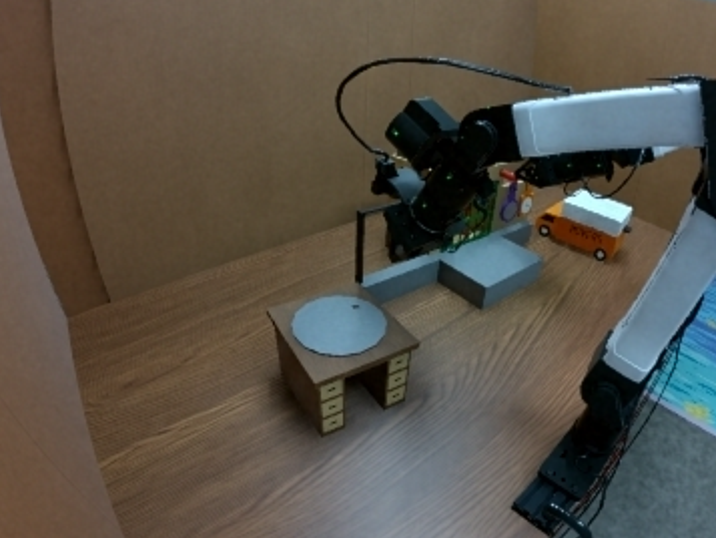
Looking at this photo, what's the depth of the surface at (456, 434)? Answer in a sentence.
The range from the camera to the surface at (456, 434) is 20.0 inches.
Looking at this photo, what's the depth of the desk near (325, 388)? Answer in a sentence.
The range from the camera to the desk near (325, 388) is 18.2 inches.
Looking at this photo, what's the depth of the flat round disc near (317, 334)? Answer in a sentence.
The range from the camera to the flat round disc near (317, 334) is 19.8 inches.
Looking at this photo, what's the depth of the white box near (606, 223)? Answer in a sentence.
The range from the camera to the white box near (606, 223) is 34.6 inches.
Looking at this photo, what's the depth of the surface at (195, 11)? Answer in a sentence.
The range from the camera to the surface at (195, 11) is 23.9 inches.
Looking at this photo, what's the depth of the surface at (117, 438)? Answer in a sentence.
The range from the camera to the surface at (117, 438) is 18.5 inches.
